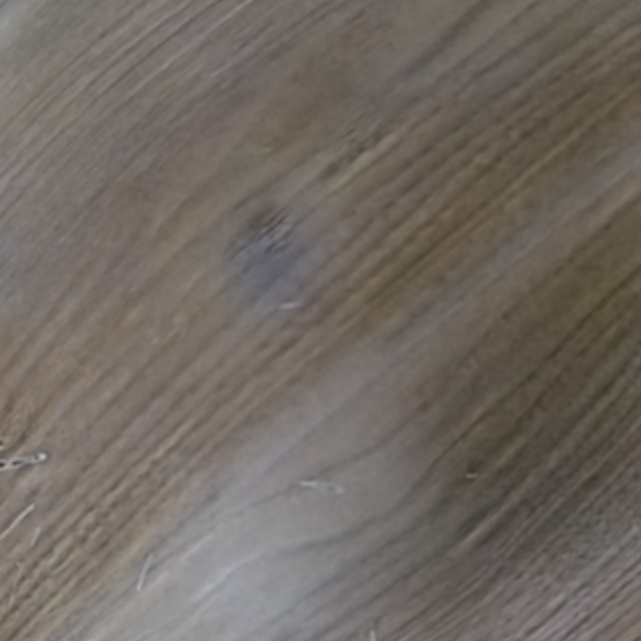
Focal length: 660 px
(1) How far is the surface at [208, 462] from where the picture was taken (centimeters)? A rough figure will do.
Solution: ~19 centimeters.
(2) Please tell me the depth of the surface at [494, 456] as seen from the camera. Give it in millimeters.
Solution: ~184 millimeters.
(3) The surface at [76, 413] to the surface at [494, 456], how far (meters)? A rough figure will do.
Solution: ~0.13 meters.
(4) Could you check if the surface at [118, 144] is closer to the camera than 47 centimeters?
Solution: Yes.
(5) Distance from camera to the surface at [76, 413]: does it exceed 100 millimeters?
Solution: Yes.
